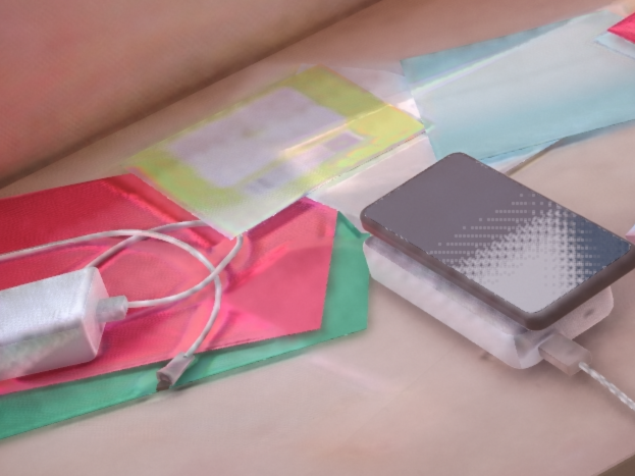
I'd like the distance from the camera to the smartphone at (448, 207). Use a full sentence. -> From the viewpoint of this photo, the smartphone at (448, 207) is 1.33 m away.
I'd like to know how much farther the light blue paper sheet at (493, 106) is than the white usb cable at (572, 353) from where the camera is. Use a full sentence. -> The extra depth of the light blue paper sheet at (493, 106) over the white usb cable at (572, 353) is 0.24 m.
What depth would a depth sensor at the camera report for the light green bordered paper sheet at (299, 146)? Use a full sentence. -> Judging by eye, the light green bordered paper sheet at (299, 146) is 1.49 m from the camera.
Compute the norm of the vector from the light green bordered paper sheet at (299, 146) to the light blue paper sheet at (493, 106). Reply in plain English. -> Straight-line distance, the light green bordered paper sheet at (299, 146) to the light blue paper sheet at (493, 106): 0.13 m.
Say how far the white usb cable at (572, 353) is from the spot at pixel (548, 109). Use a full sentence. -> In the real scene, the white usb cable at (572, 353) and the spot at pixel (548, 109) are separated by 0.26 m, point to point.
